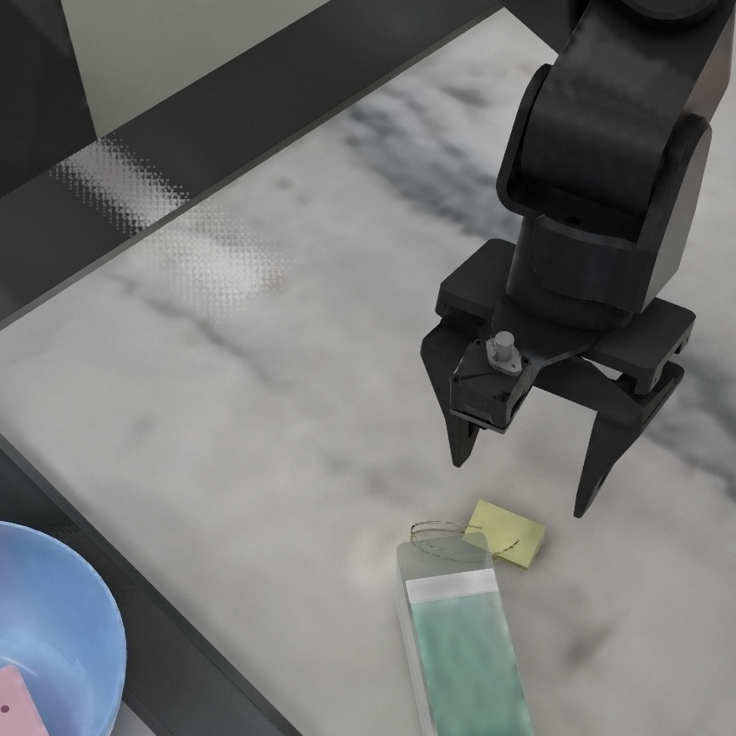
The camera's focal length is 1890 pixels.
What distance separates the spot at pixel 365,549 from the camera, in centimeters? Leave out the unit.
90.5
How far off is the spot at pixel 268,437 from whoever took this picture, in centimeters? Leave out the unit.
94.7
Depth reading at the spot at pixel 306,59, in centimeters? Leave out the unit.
112.1
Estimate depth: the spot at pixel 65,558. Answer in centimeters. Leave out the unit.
82.6
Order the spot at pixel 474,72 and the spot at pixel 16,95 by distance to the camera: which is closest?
spot at pixel 474,72
